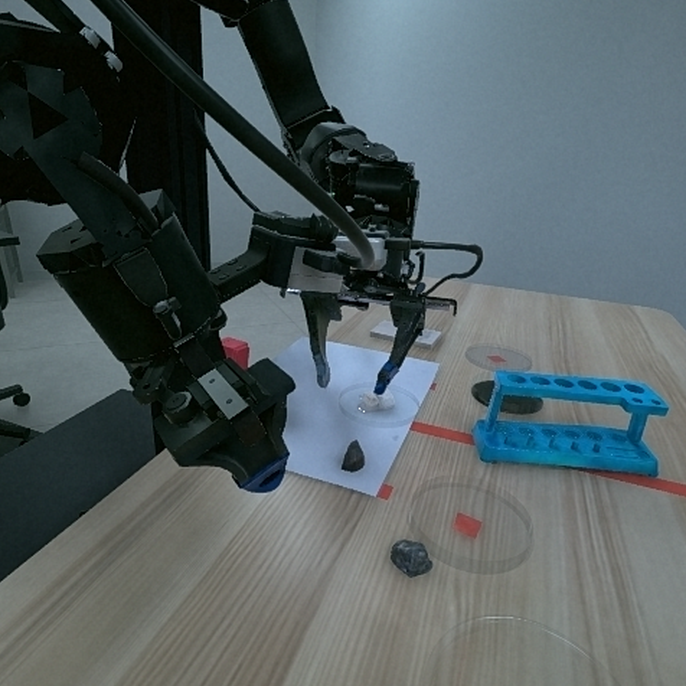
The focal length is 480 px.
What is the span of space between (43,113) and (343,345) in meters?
0.55

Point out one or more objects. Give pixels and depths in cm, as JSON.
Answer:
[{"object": "blue test tube rack", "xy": [577, 450], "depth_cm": 45.7}, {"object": "dark grey mineral", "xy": [415, 558], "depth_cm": 32.9}, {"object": "clear petri dish", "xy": [479, 538], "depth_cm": 36.3}]

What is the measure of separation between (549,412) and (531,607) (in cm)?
28.6

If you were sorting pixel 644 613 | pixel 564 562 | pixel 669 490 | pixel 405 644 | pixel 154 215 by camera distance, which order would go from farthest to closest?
pixel 669 490 → pixel 564 562 → pixel 644 613 → pixel 405 644 → pixel 154 215

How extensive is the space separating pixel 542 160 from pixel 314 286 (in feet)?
5.34

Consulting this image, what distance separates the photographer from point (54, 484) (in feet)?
2.36

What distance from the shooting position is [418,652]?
28.1cm

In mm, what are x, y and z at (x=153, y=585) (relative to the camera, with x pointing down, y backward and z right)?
(161, -312, -125)

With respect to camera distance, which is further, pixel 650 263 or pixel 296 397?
pixel 650 263

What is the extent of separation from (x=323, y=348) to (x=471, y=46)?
77.04 inches

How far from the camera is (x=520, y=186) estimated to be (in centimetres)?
171.6

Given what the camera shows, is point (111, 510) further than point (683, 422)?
No

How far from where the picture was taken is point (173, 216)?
21.0 cm

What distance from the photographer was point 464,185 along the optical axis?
6.663ft

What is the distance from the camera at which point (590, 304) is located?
984mm

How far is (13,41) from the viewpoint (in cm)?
15.0

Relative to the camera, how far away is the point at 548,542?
36.8 cm

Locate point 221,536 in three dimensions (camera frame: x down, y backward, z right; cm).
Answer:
(14.5, -35.5, -9.1)
